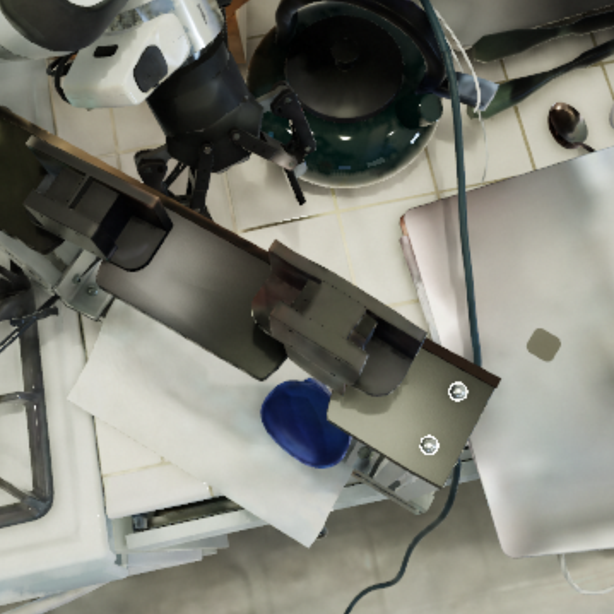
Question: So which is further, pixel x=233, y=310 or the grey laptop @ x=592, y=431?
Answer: The grey laptop @ x=592, y=431.

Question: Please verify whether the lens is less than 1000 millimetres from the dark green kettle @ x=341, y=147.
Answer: Yes.

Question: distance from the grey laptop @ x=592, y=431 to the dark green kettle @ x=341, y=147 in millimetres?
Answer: Approx. 355 millimetres.

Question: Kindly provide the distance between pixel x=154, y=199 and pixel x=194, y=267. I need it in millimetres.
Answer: Approx. 58 millimetres.

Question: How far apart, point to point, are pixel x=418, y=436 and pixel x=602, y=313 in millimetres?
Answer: Approx. 298 millimetres.

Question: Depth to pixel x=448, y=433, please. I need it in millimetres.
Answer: Approx. 495 millimetres.

